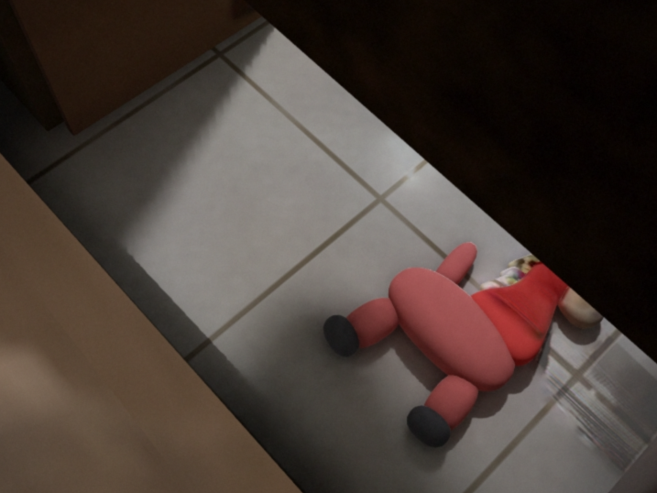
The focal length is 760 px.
### I'd like the distance from the camera to the surface at <583, 219>. Answer in cm. A rough figure will do.
43

### Order the surface at <629, 125> and the red plush toy at <481, 328> by distance to the camera: which is closest?
surface at <629, 125>

### how far is it the surface at <431, 296> to the red plush toy at <481, 328>
Answer in cm. A rough figure will do.
8

### The surface at <528, 332> is further than the surface at <605, 244> by how much, in cm? A rough figure will do.
54

